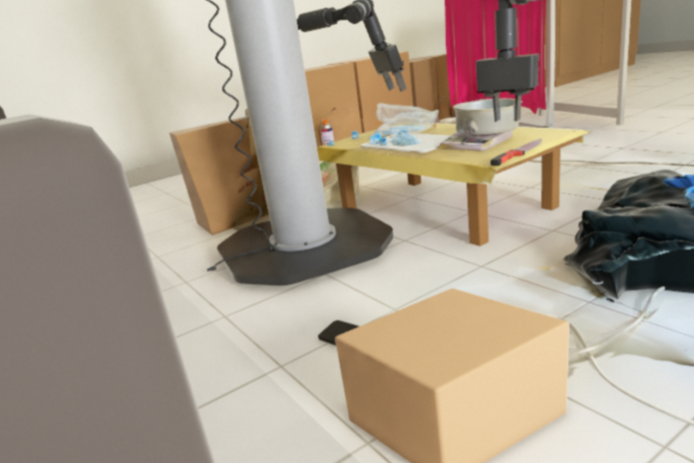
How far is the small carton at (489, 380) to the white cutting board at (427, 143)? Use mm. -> I get 1082 millimeters.
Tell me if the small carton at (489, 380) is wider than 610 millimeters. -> no
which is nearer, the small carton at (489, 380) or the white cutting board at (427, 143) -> The small carton sits closer.
